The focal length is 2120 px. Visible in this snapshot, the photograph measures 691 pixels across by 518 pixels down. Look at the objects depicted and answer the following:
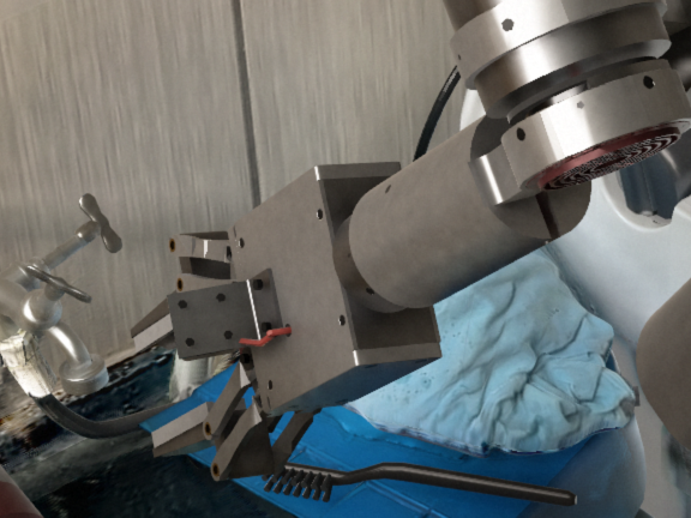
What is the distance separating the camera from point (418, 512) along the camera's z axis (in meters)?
1.152

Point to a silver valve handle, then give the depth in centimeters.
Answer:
(112, 244), 116.9 centimeters

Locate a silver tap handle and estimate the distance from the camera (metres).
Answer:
(52, 287), 1.058 metres

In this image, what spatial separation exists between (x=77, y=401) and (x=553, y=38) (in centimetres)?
71.0

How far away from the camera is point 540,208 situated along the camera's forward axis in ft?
2.438

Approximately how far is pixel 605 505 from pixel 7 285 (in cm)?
35.7

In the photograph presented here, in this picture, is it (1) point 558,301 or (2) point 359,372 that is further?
(1) point 558,301

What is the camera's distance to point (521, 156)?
2.267 feet

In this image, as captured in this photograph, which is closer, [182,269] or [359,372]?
[359,372]

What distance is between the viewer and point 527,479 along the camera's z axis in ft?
3.817

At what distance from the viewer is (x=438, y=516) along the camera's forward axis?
1.144 meters

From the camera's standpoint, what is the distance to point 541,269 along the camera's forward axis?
1.246m

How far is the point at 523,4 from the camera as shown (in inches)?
26.63

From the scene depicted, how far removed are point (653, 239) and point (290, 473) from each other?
0.267 meters

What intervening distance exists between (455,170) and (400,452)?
0.478 meters

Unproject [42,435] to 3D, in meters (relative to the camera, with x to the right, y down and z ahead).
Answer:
(-0.188, 0.110, 1.318)

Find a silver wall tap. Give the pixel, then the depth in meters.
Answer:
(5, 294), 1.126 meters

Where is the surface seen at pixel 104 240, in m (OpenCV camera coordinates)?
(-0.132, -0.010, 1.168)

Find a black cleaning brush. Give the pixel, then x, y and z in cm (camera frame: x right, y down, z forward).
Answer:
(311, 481), at (-1.9, 12.2, 116.8)

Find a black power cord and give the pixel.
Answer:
(431,127)

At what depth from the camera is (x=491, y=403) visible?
1.158m

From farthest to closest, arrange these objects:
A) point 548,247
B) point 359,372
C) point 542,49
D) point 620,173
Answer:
point 548,247
point 620,173
point 359,372
point 542,49
